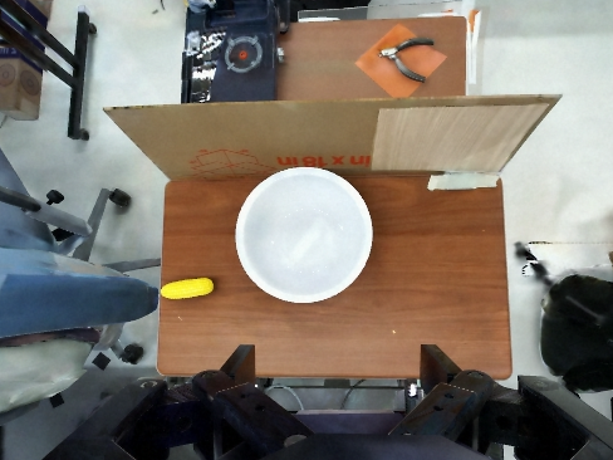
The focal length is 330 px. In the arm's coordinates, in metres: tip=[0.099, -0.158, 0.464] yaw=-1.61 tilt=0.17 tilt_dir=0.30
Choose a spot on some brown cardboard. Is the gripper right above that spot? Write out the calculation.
Brown cardboard: pixel (250, 137)
Where the gripper would land: (341, 311)
Gap right in the image ≈ -0.137 m
Gap up in the image ≈ 0.268 m
Image right, in the arm's axes = (cos(yaw), sin(yaw)) = (cos(-1.61), sin(-1.61)) = (-0.039, -0.999)
Image up, in the arm's axes = (-sin(yaw), cos(yaw)) = (0.999, -0.039)
Move = gap right * image right + gap up * image up = -0.137 * (-0.039, -0.999) + 0.268 * (0.999, -0.039) = (0.273, 0.126) m
Goal = tip + move = (0.099, -0.158) + (0.273, 0.126) = (0.372, -0.032) m
Distance to move = sqrt(0.273^2 + 0.126^2) = 0.301 m
Lined up (within 0.02 m)? 0.301 >= 0.02, so no
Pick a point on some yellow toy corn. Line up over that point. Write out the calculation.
Yellow toy corn: pixel (181, 290)
Where the gripper would land: (341, 311)
Gap right in the image ≈ -0.264 m
Gap up in the image ≈ 0.035 m
Image right, in the arm's axes = (cos(yaw), sin(yaw)) = (cos(-1.61), sin(-1.61)) = (-0.039, -0.999)
Image up, in the arm's axes = (-sin(yaw), cos(yaw)) = (0.999, -0.039)
Move = gap right * image right + gap up * image up = -0.264 * (-0.039, -0.999) + 0.035 * (0.999, -0.039) = (0.045, 0.262) m
Goal = tip + move = (0.099, -0.158) + (0.045, 0.262) = (0.144, 0.104) m
Distance to move = sqrt(0.045^2 + 0.262^2) = 0.266 m
Lined up to begin with (within 0.02 m)? 0.266 >= 0.02, so no
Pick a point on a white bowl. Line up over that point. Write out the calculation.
White bowl: pixel (289, 218)
Where the gripper would land: (341, 311)
Gap right in the image ≈ -0.088 m
Gap up in the image ≈ 0.162 m
Image right, in the arm's axes = (cos(yaw), sin(yaw)) = (cos(-1.61), sin(-1.61)) = (-0.039, -0.999)
Image up, in the arm's axes = (-sin(yaw), cos(yaw)) = (0.999, -0.039)
Move = gap right * image right + gap up * image up = -0.088 * (-0.039, -0.999) + 0.162 * (0.999, -0.039) = (0.165, 0.082) m
Goal = tip + move = (0.099, -0.158) + (0.165, 0.082) = (0.264, -0.076) m
Distance to move = sqrt(0.165^2 + 0.082^2) = 0.184 m
Lined up to begin with (within 0.02 m)? 0.184 >= 0.02, so no
